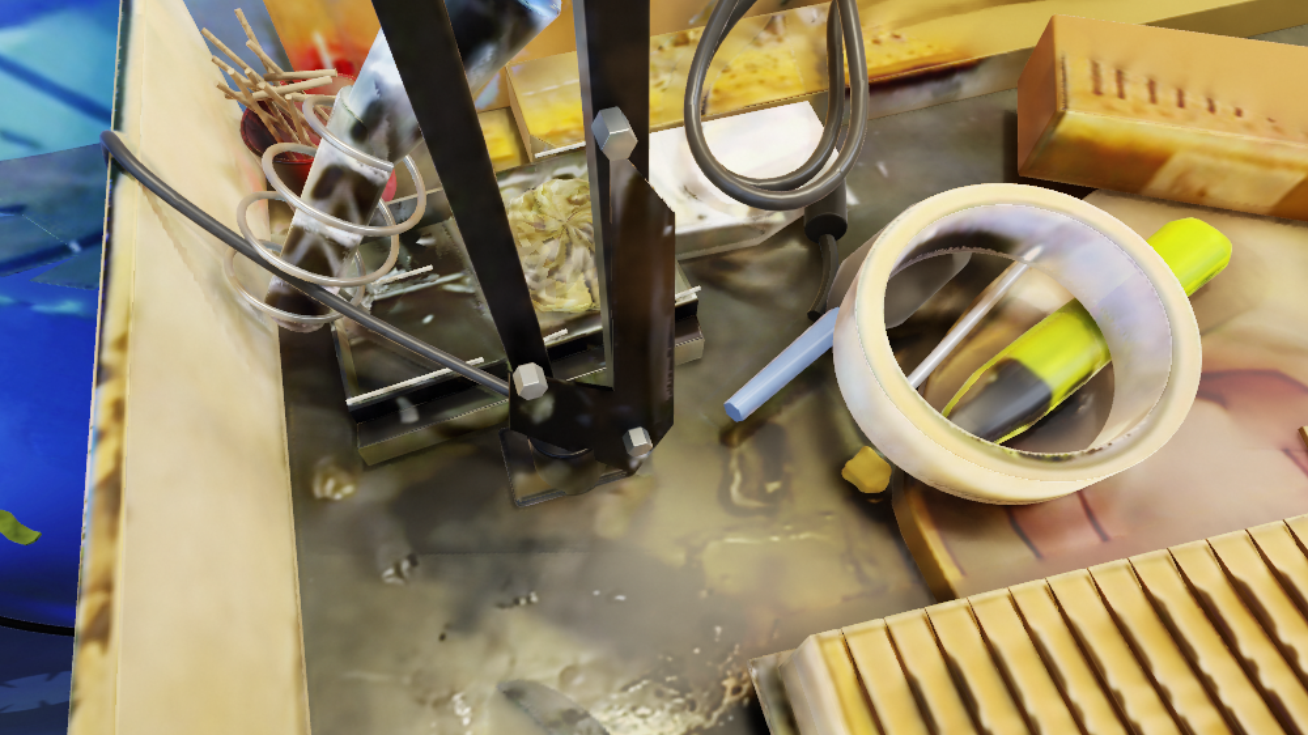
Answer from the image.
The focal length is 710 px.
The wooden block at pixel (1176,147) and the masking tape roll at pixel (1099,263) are 8.5 cm apart.
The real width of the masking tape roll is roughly 9.2 cm.
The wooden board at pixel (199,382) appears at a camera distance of 18.4 cm.
